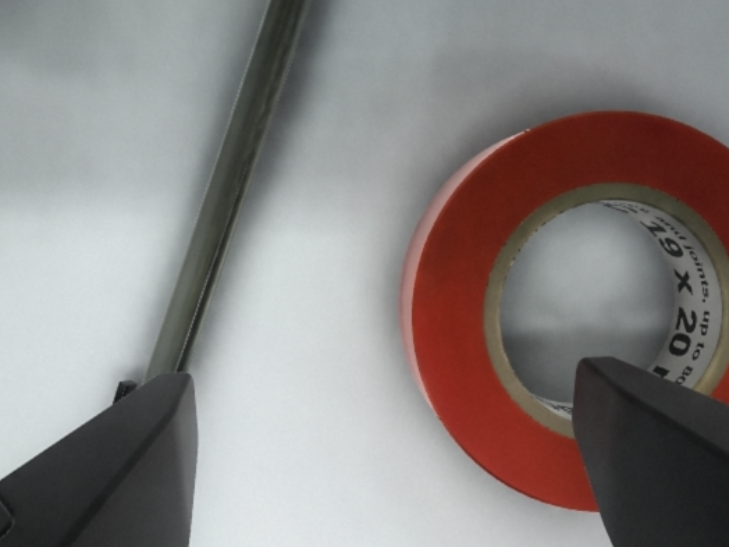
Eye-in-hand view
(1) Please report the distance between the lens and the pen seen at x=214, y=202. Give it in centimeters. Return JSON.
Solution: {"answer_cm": 14.6}
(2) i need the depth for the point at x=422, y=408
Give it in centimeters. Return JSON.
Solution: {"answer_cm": 15.8}
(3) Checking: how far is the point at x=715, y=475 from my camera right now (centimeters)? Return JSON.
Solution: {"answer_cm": 7.8}
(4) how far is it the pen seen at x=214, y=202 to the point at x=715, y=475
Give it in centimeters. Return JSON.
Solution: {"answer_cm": 9.4}
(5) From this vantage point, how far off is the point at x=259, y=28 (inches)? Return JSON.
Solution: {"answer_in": 5.8}
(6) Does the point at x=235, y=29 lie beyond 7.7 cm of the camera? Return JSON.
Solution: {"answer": true}
